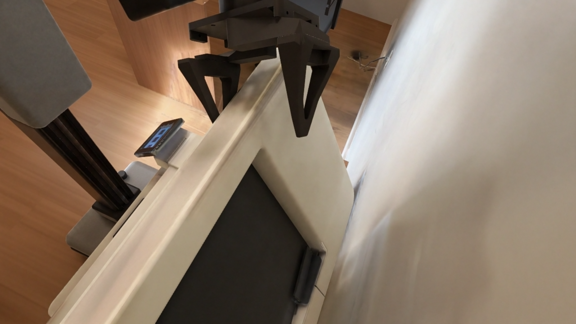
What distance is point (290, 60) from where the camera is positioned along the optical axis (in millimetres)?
204

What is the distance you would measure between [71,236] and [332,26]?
1831 mm

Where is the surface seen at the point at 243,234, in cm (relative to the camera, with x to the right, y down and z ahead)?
(-4.5, 7.3, 28.8)

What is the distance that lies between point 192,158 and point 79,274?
41.7 centimetres

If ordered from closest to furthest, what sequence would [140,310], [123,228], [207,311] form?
[140,310] < [207,311] < [123,228]

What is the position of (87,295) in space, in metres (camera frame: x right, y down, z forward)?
(-0.128, 0.085, 0.182)

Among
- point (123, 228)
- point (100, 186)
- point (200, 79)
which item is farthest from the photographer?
point (100, 186)

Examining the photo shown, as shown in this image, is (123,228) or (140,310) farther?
(123,228)

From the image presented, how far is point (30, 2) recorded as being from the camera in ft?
1.68

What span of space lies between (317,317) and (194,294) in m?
0.24

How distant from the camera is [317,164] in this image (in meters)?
0.38

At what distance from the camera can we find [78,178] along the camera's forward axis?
100.1cm

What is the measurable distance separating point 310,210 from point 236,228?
118 millimetres

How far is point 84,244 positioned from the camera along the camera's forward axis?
120.7 cm

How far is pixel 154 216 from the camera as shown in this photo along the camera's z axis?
210 mm

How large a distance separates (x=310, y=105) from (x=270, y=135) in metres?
0.06

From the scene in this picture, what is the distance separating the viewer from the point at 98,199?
1159 millimetres

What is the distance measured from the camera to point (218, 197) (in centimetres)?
22.4

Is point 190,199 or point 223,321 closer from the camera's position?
point 190,199

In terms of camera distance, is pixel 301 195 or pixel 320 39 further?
pixel 301 195

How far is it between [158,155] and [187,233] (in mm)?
384

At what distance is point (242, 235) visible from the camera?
28.6cm

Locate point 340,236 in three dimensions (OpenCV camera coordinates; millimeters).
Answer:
(86, 121, 467)
